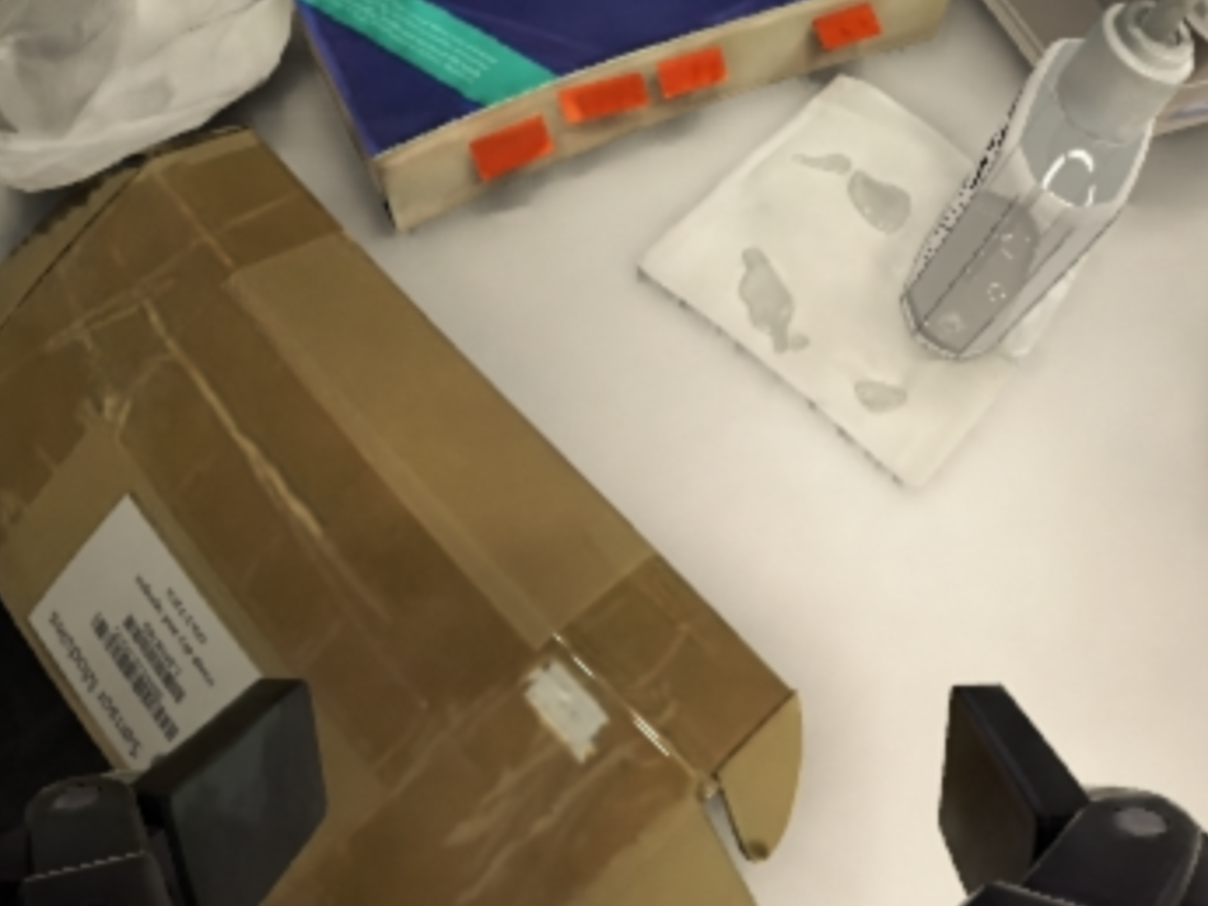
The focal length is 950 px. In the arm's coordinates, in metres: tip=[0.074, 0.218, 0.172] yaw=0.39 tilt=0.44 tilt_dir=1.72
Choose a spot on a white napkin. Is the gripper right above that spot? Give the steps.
White napkin: pixel (782, 260)
Spot straight below the gripper: (620, 725)
Gap right in the picture ≈ 0.054 m
Gap up in the picture ≈ 0.161 m
Picture right, in the arm's axes = (cos(yaw), sin(yaw)) = (cos(0.39), sin(0.39)) = (0.925, 0.380)
Picture up, in the arm's axes = (-sin(yaw), cos(yaw)) = (-0.380, 0.925)
Move = gap right · picture right + gap up · picture up = 0.054 · (0.925, 0.380) + 0.161 · (-0.380, 0.925) = (-0.011, 0.169) m
Target = tip + move = (0.074, 0.218) + (-0.011, 0.169) = (0.063, 0.387) m
Distance to move = √((-0.011)² + 0.169²) = 0.169 m
Lined up (within 0.02 m)? 0.169 ≥ 0.02, so no
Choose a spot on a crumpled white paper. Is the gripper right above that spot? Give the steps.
Crumpled white paper: pixel (26, 110)
Spot straight below the gripper: (620, 725)
Gap right in the picture ≈ -0.245 m
Gap up in the picture ≈ 0.224 m
Picture right, in the arm's axes = (cos(yaw), sin(yaw)) = (cos(0.39), sin(0.39)) = (0.925, 0.380)
Picture up, in the arm's axes = (-sin(yaw), cos(yaw)) = (-0.380, 0.925)
Move = gap right · picture right + gap up · picture up = -0.245 · (0.925, 0.380) + 0.224 · (-0.380, 0.925) = (-0.312, 0.114) m
Target = tip + move = (0.074, 0.218) + (-0.312, 0.114) = (-0.238, 0.332) m
Distance to move = √((-0.312)² + 0.114²) = 0.332 m
Lined up (within 0.02 m)? 0.332 ≥ 0.02, so no
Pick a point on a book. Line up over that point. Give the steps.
Book: pixel (547, 33)
Spot straight below the gripper: (620, 725)
Gap right in the picture ≈ -0.030 m
Gap up in the picture ≈ 0.223 m
Picture right, in the arm's axes = (cos(yaw), sin(yaw)) = (cos(0.39), sin(0.39)) = (0.925, 0.380)
Picture up, in the arm's axes = (-sin(yaw), cos(yaw)) = (-0.380, 0.925)
Move = gap right · picture right + gap up · picture up = -0.030 · (0.925, 0.380) + 0.223 · (-0.380, 0.925) = (-0.112, 0.195) m
Target = tip + move = (0.074, 0.218) + (-0.112, 0.195) = (-0.038, 0.413) m
Distance to move = √((-0.112)² + 0.195²) = 0.225 m
Lined up to begin with (within 0.02 m)? 0.225 ≥ 0.02, so no
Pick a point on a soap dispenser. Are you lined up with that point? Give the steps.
Soap dispenser: pixel (1087, 131)
Spot straight below the gripper: (620, 725)
Gap right in the picture ≈ 0.116 m
Gap up in the picture ≈ 0.149 m
Picture right, in the arm's axes = (cos(yaw), sin(yaw)) = (cos(0.39), sin(0.39)) = (0.925, 0.380)
Picture up, in the arm's axes = (-sin(yaw), cos(yaw)) = (-0.380, 0.925)
Move = gap right · picture right + gap up · picture up = 0.116 · (0.925, 0.380) + 0.149 · (-0.380, 0.925) = (0.051, 0.182) m
Target = tip + move = (0.074, 0.218) + (0.051, 0.182) = (0.125, 0.400) m
Distance to move = √(0.051² + 0.182²) = 0.189 m
Lined up (within 0.02 m)? 0.189 ≥ 0.02, so no
